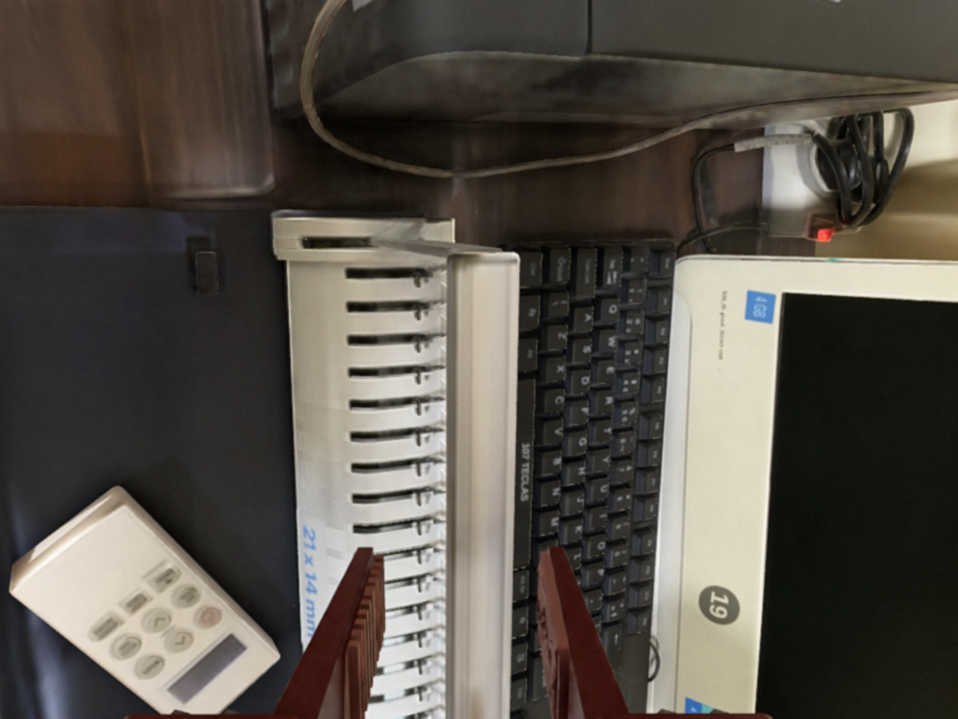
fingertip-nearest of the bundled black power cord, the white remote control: The white remote control
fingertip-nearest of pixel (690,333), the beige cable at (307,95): The beige cable at (307,95)
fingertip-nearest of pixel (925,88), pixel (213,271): Pixel (213,271)
